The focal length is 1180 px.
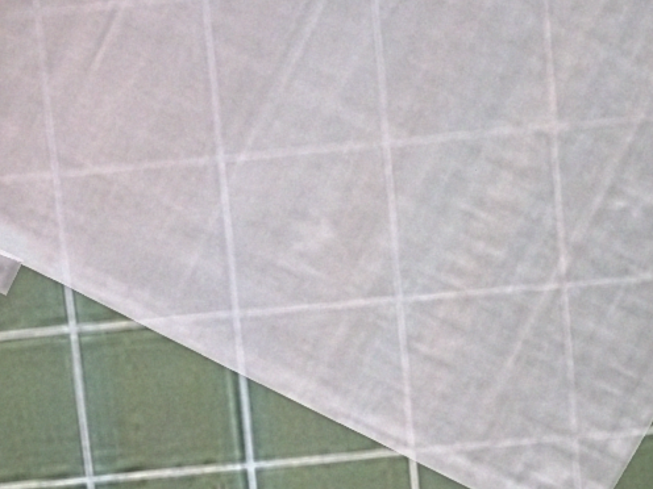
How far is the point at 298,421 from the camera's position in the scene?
1.194 feet

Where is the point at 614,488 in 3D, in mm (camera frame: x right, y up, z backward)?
(89, -76, -369)

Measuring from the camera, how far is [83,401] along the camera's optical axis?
1.183ft

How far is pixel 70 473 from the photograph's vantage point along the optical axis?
0.362 metres

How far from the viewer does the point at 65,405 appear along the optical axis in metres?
0.360

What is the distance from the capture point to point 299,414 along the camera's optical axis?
36.4 centimetres

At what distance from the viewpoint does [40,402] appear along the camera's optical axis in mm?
360

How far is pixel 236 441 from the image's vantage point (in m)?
0.364

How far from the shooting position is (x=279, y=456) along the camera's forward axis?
1.196 feet

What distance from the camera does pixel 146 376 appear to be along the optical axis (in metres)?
0.361
